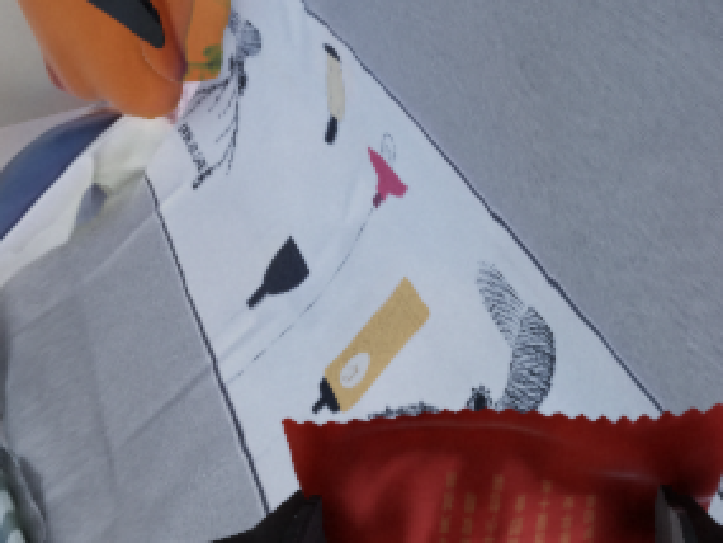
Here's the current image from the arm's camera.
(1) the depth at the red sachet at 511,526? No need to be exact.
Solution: approx. 12 centimetres
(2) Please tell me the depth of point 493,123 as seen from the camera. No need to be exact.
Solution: approx. 59 centimetres
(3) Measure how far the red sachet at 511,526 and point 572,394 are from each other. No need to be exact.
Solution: approx. 48 centimetres
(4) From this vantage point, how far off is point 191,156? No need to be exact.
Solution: approx. 116 centimetres
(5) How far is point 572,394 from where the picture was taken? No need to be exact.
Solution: approx. 58 centimetres
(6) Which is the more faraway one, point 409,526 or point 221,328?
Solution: point 221,328
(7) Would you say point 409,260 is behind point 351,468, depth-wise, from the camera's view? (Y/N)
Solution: Y
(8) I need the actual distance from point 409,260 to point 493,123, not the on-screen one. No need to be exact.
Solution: approx. 21 centimetres
